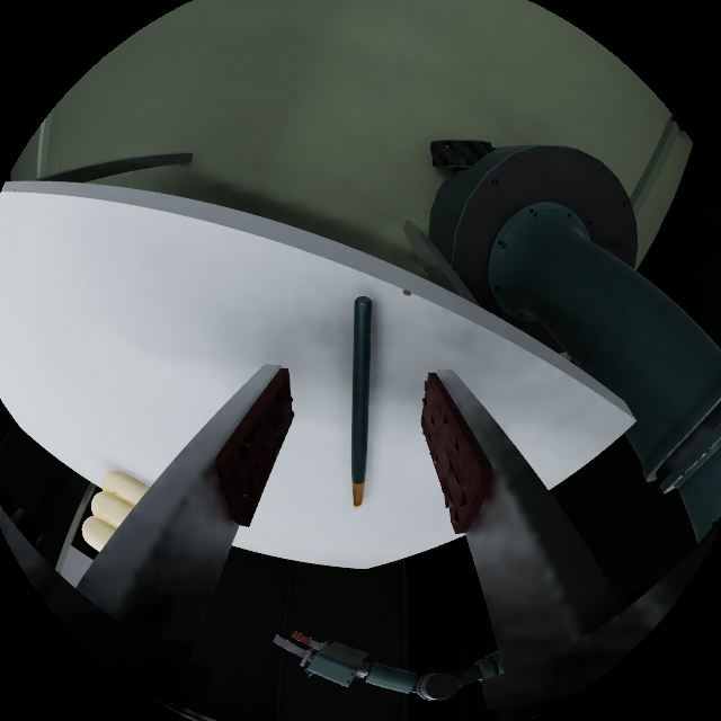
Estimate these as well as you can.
Question: Tell me how far into the scene the spot at pixel (101, 457) sits, measured from the camera.
Answer: 19.1 centimeters

Question: Distance between the spot at pixel (211, 254) and the thin dark rod near (366, 337) please
Answer: 5.4 centimeters

Question: I want the one farther from the camera, the spot at pixel (616, 435) or the spot at pixel (432, 443).
Answer: The spot at pixel (616, 435)

Question: What's the camera depth reading for the thin dark rod near (366, 337)?
Answer: 8.0 centimeters

Question: Say whether the spot at pixel (466, 602) is located less than 40 centimeters from the camera that shot this. (Y/N)
Answer: N

